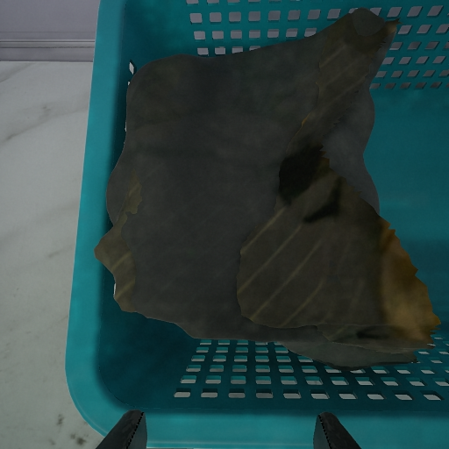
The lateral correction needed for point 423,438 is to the right.
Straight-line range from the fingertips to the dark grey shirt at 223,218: 7.5 cm.
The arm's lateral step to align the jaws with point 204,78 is 1.5 cm to the left.
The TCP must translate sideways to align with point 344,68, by 6.1 cm to the right.
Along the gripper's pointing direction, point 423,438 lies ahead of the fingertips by 2.4 cm.
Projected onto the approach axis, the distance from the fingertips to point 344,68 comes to 11.9 cm.
